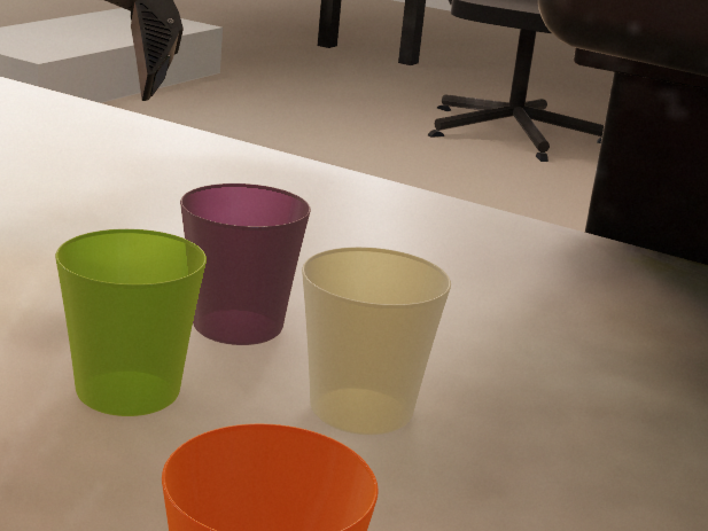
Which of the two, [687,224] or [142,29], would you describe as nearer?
[142,29]

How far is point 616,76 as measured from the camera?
0.997 m

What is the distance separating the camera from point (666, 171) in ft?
3.270

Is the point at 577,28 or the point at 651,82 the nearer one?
the point at 577,28

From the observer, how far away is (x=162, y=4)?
2.545ft

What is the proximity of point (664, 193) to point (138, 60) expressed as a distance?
47.7 cm

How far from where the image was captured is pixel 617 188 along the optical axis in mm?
1022

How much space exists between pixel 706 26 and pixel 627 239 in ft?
0.956

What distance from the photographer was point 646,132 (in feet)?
3.265

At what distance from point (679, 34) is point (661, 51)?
19 mm

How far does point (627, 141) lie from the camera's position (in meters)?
1.006

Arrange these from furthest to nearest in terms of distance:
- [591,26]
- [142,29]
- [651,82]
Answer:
1. [651,82]
2. [591,26]
3. [142,29]

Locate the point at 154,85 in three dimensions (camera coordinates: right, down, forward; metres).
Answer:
(-0.131, -0.118, 0.753)

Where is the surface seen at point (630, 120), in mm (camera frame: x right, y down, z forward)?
(235, -123, 999)

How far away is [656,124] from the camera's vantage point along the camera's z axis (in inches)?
38.94

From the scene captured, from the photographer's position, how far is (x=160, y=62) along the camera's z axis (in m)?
0.747

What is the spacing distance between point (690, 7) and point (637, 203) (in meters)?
0.271

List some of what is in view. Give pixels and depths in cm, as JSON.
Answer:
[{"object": "purple plastic cup", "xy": [233, 289], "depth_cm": 69.1}, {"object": "pale yellow plastic cup", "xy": [371, 315], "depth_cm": 58.8}, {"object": "green plastic cup", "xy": [125, 320], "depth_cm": 58.7}]
